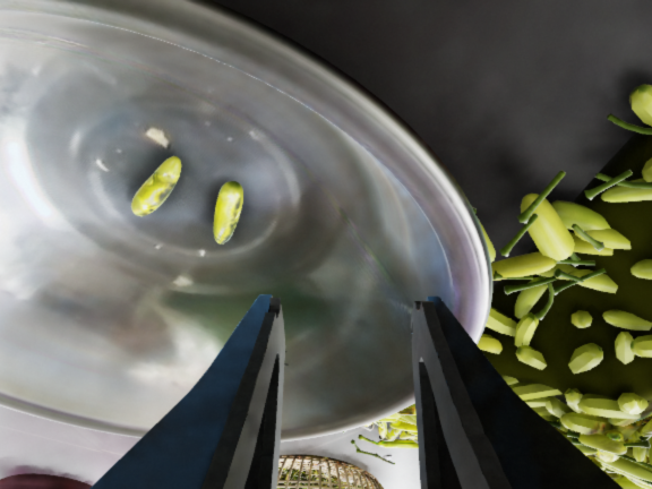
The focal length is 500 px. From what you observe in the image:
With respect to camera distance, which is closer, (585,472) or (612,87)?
(585,472)

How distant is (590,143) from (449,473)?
0.173m

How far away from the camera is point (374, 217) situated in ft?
0.749

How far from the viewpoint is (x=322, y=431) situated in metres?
0.281

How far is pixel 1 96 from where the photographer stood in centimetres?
20.4

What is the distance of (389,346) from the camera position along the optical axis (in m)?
0.247

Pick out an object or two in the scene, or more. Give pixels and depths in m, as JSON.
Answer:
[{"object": "basket", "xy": [324, 461], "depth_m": 0.515}]

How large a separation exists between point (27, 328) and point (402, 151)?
0.244 meters

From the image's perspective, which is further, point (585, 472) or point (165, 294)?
point (165, 294)

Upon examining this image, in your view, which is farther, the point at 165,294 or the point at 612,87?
the point at 165,294

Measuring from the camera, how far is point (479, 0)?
0.173 metres

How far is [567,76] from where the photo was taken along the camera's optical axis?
192mm

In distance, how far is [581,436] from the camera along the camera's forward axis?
298 mm

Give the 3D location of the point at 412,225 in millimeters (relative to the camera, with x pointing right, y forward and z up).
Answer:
(33, 189, 7)

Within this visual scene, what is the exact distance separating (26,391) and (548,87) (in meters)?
0.298

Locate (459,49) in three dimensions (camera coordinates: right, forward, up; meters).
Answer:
(0.050, 0.186, 0.073)

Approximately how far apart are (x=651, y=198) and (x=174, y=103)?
0.670ft

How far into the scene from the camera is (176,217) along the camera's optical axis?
10.27 inches
